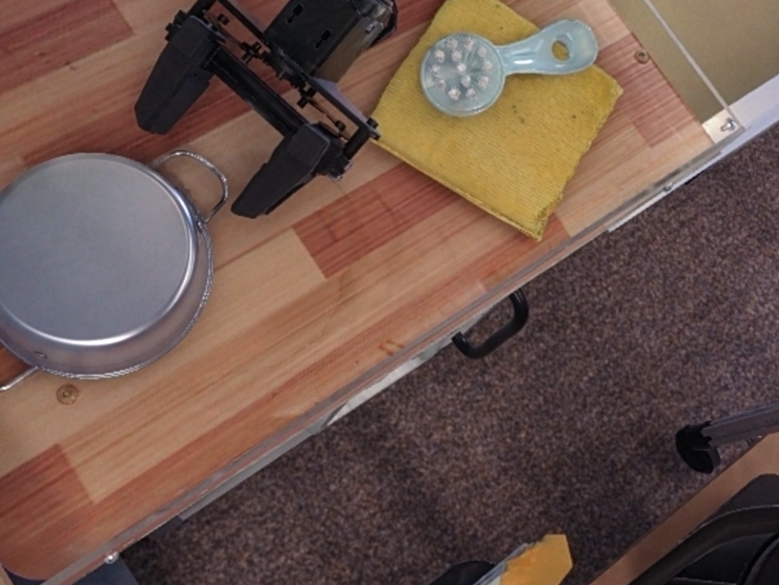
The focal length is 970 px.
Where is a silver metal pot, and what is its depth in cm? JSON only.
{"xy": [56, 243], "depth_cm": 39.0}
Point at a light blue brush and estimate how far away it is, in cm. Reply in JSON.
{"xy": [465, 67], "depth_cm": 45.6}
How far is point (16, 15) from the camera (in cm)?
44.7
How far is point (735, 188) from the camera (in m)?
1.140
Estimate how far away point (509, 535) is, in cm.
95.5
